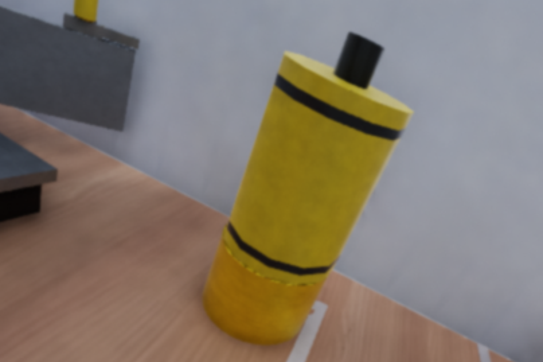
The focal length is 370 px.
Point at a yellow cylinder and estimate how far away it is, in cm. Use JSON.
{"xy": [286, 240], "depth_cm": 21.4}
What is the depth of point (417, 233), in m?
0.341
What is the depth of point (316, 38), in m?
0.298
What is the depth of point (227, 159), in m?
0.357
